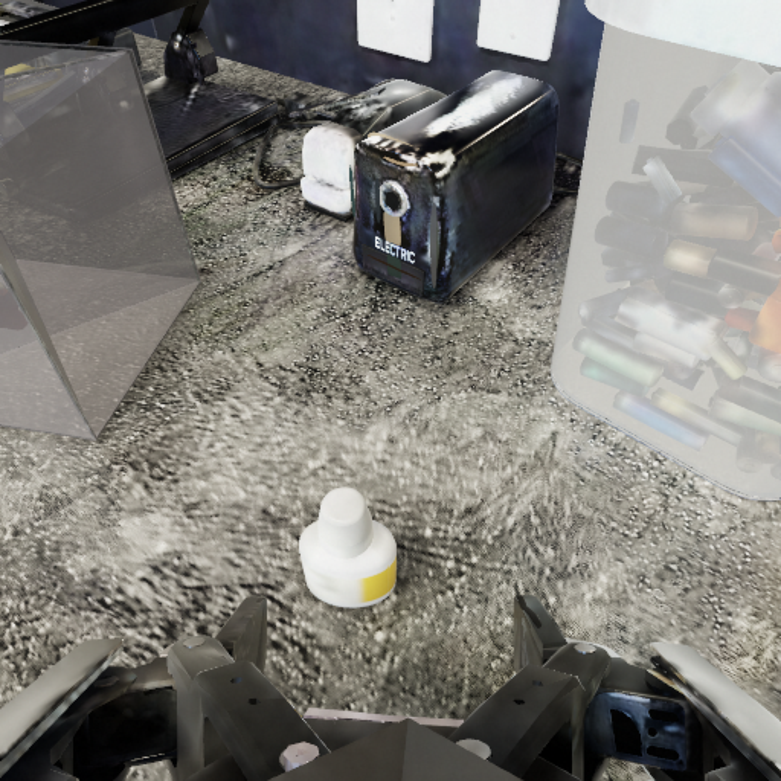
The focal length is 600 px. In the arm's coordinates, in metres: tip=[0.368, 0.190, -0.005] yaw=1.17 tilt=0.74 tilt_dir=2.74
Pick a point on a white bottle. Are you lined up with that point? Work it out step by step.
White bottle: at (379, 562)
Spot straight below the gripper: (390, 695)
Gap right in the image: about -0.004 m
Gap up in the image: about 0.041 m
Image right, in the arm's axes = (cos(yaw), sin(yaw)) = (cos(1.17), sin(1.17)) = (0.390, 0.921)
Image up, in the arm's axes = (-sin(yaw), cos(yaw)) = (-0.921, 0.390)
Move = gap right * image right + gap up * image up = -0.004 * (0.390, 0.921) + 0.041 * (-0.921, 0.390) = (-0.039, 0.012) m
Target = tip + move = (0.368, 0.190) + (-0.039, 0.012) = (0.329, 0.202) m
Length of the move = sqrt((-0.039)^2 + 0.012^2) = 0.041 m
Lined up (within 0.02 m)? 0.041 >= 0.02, so no
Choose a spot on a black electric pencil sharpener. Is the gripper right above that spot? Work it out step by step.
Black electric pencil sharpener: at (441, 217)
Spot straight below the gripper: (390, 695)
Gap right in the image: about 0.033 m
Gap up in the image: about 0.254 m
Image right, in the arm's axes = (cos(yaw), sin(yaw)) = (cos(1.17), sin(1.17)) = (0.390, 0.921)
Image up, in the arm's axes = (-sin(yaw), cos(yaw)) = (-0.921, 0.390)
Move = gap right * image right + gap up * image up = 0.033 * (0.390, 0.921) + 0.254 * (-0.921, 0.390) = (-0.221, 0.129) m
Target = tip + move = (0.368, 0.190) + (-0.221, 0.129) = (0.147, 0.319) m
Length of the move = sqrt((-0.221)^2 + 0.129^2) = 0.256 m
Lined up (within 0.02 m)? 0.256 >= 0.02, so no
